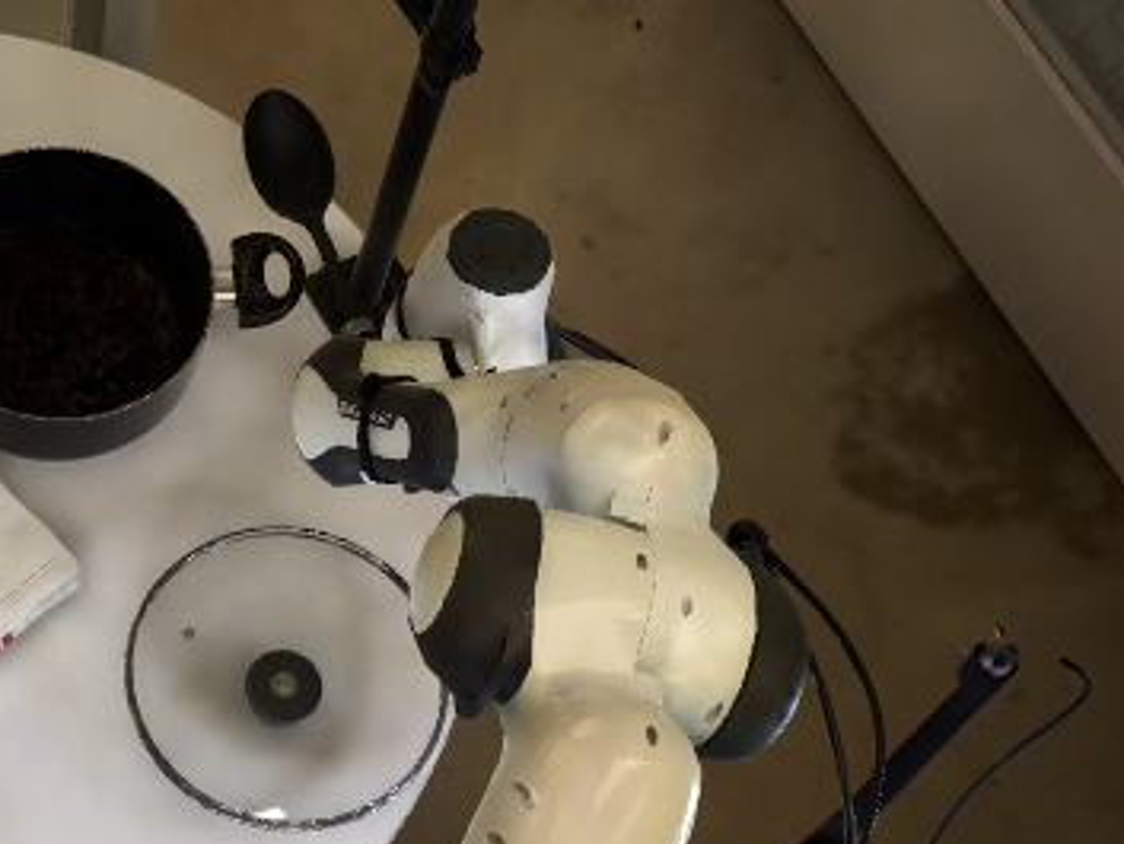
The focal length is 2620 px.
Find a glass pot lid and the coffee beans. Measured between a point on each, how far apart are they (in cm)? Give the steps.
Glass pot lid: pixel (278, 708), depth ≈ 199.1 cm
Coffee beans: pixel (23, 288), depth ≈ 213.0 cm
Gap across the image ≈ 39.3 cm
Depth gap = 213.0 - 199.1 = 13.9 cm
Total distance = sqrt(gap across the image^2 + depth gap^2) = sqrt(39.3^2 + 13.9^2) = 41.7 cm
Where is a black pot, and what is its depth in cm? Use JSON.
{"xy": [7, 205], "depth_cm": 213.9}
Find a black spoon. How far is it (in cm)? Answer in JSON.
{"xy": [272, 135], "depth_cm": 213.2}
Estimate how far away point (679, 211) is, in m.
3.132
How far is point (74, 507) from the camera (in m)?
2.073
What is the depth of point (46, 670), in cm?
201.5
